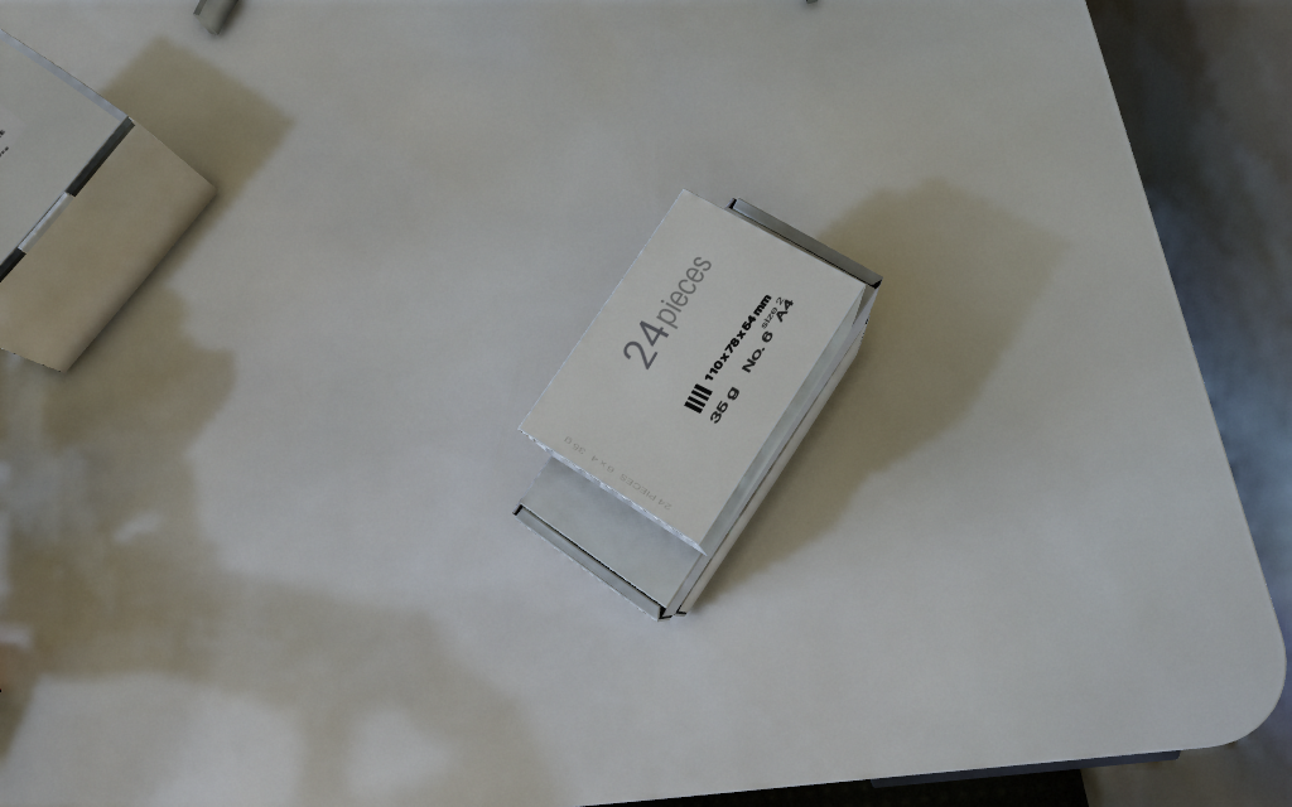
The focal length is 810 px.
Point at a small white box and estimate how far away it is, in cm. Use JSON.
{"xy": [630, 386], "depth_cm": 29.1}
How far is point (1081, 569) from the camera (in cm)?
40.3
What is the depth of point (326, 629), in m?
0.444
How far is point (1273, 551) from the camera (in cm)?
68.0
